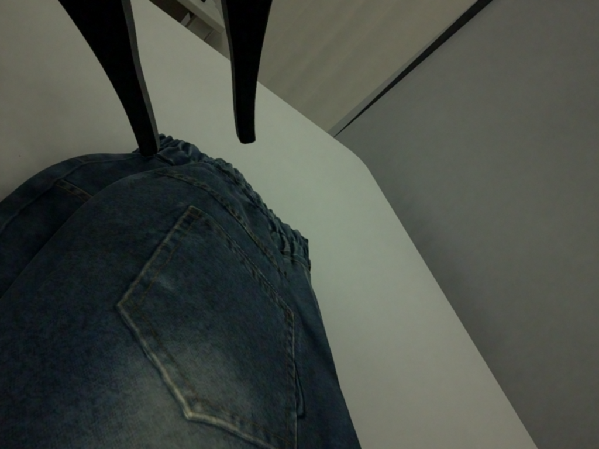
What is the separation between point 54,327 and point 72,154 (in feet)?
0.60

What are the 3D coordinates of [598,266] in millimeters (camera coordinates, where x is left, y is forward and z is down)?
(-303, 680, 42)

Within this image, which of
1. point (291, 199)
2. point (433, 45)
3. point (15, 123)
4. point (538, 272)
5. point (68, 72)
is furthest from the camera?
point (433, 45)

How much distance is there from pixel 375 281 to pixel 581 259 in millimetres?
238

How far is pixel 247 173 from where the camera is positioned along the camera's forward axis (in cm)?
58.2

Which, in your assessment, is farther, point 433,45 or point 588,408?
point 433,45

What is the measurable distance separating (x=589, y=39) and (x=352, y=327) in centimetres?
53.1

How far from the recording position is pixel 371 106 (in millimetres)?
1059

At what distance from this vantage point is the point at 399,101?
1014mm

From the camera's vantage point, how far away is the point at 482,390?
60.7cm

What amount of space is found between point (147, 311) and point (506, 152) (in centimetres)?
65.8

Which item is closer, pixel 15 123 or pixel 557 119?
pixel 15 123

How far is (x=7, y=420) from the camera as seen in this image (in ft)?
0.62

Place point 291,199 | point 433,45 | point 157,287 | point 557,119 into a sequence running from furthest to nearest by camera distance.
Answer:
1. point 433,45
2. point 557,119
3. point 291,199
4. point 157,287

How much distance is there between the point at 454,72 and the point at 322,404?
72.8cm

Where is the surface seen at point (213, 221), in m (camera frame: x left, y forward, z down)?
(0.046, 0.356, -0.001)

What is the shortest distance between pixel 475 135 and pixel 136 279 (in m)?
0.68

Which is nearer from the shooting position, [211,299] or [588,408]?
[211,299]

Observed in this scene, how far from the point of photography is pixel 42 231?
0.29m

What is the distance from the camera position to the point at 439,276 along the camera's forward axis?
82.0cm

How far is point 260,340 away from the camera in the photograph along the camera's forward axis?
310mm

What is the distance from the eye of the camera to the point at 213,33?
1.72 m

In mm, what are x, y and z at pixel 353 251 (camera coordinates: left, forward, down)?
(-51, 634, 26)
